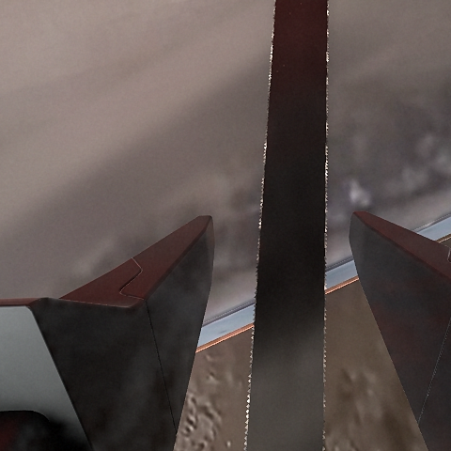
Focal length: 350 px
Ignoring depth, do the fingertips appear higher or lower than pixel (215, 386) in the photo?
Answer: Higher
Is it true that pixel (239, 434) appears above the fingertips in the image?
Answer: No
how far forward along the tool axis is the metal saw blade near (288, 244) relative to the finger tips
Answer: 0.5 centimetres
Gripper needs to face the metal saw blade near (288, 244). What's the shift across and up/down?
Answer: Right 0.3 centimetres; down 0.9 centimetres
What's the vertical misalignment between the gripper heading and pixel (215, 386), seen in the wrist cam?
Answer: Down 19.3 centimetres
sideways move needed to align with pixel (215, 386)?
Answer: Left 4.3 centimetres
